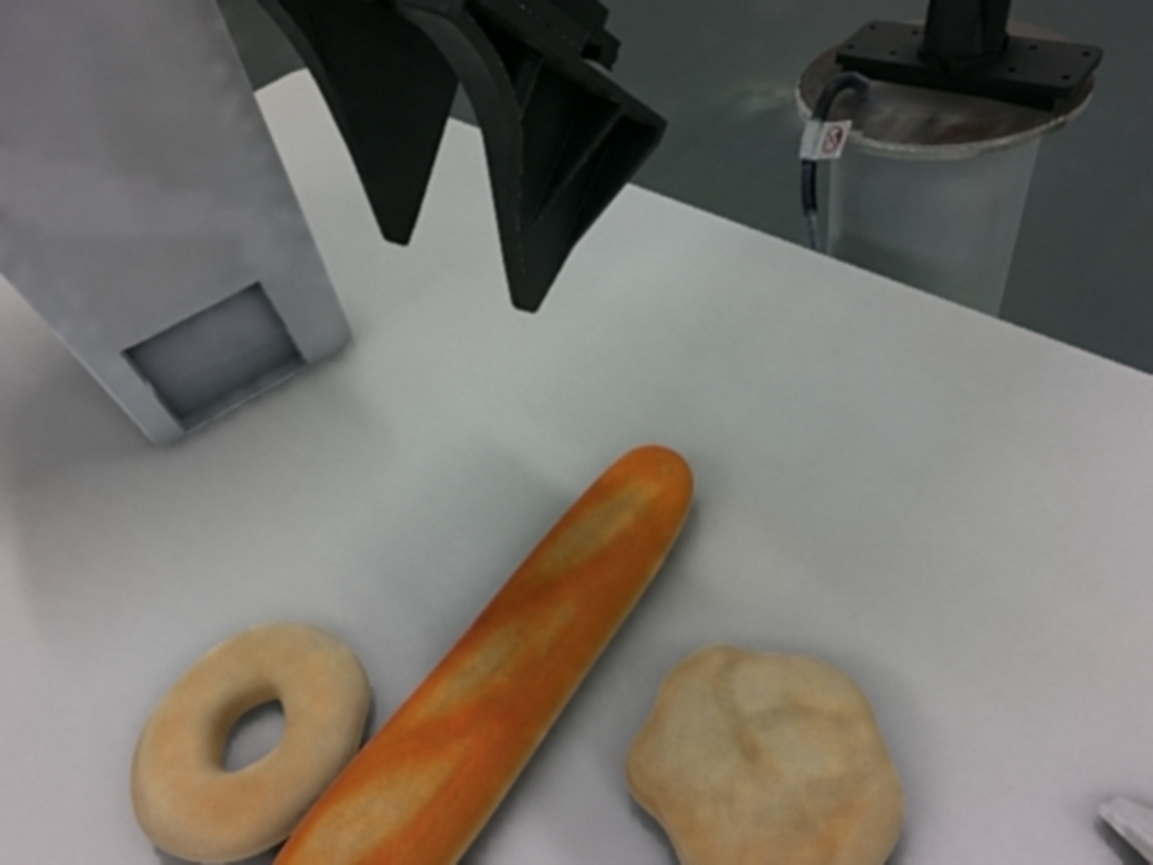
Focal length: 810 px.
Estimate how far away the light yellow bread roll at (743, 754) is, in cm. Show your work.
Actual size ≈ 9.9 cm
Edge pixels: (626, 754), (889, 754)
Apparent size = 889 - 626 = 263 px
Depth = focal length · actual size / apparent size = 810 · 9.9 / 263 = 30.5 cm
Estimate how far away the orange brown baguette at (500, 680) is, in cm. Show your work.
Actual size ≈ 5.6 cm
Edge pixels: (456, 642), (551, 724)
Apparent size = √((551 - 456)² + (724 - 642)²) = 125 px
Depth = focal length · actual size / apparent size = 810 · 5.6 / 125 = 36.3 cm
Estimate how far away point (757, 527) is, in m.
0.414
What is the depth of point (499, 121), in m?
0.230
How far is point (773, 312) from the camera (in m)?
0.520
